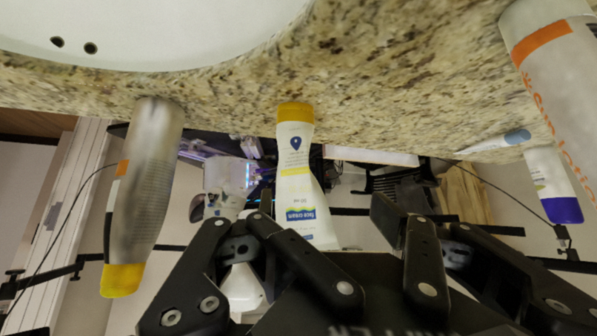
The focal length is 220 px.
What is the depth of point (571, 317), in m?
0.06
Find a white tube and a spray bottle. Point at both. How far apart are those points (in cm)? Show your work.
White tube: at (295, 213), depth: about 21.9 cm
Spray bottle: at (132, 188), depth: about 20.8 cm
Offset across the image: about 15.8 cm
Depth offset = 21.9 - 20.8 = 1.1 cm
Total distance = sqrt(offset across the image^2 + depth offset^2) = sqrt(15.8^2 + 1.1^2) = 15.8 cm
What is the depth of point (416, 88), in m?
0.22
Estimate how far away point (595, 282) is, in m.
1.01
